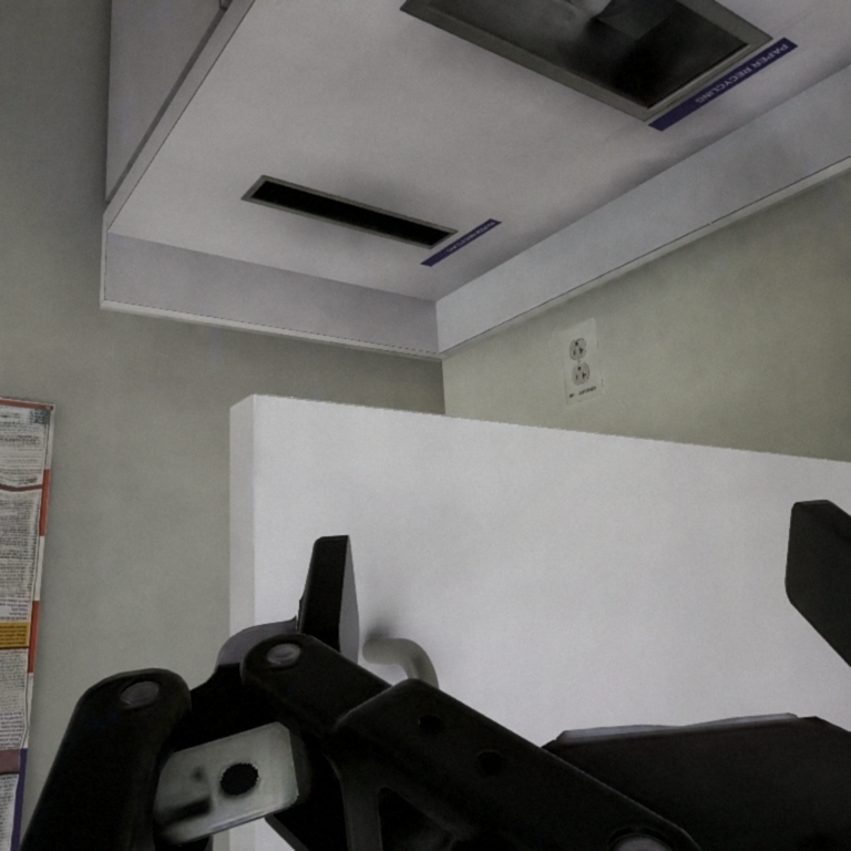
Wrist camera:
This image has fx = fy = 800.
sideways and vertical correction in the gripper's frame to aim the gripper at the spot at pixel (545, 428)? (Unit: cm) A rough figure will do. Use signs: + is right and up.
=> [2, -2]
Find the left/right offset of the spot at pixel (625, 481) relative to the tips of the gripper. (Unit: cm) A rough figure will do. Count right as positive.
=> 6
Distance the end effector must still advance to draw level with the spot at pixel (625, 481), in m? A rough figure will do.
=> 0.14
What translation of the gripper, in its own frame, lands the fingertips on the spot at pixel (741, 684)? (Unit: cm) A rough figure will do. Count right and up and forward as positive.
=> [11, -13, 13]
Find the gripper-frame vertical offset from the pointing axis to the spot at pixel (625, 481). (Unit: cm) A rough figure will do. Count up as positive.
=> -4
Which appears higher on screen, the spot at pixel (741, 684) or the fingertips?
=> the fingertips
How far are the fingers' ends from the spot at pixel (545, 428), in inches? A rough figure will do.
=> 5
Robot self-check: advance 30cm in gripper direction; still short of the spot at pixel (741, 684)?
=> no
